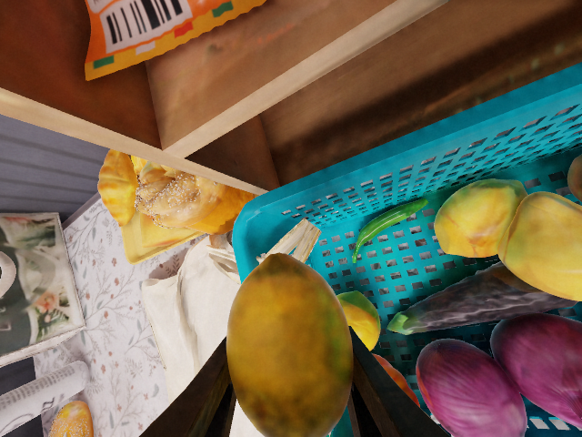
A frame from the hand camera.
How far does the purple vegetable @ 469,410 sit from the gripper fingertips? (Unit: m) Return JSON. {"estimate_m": 0.158}
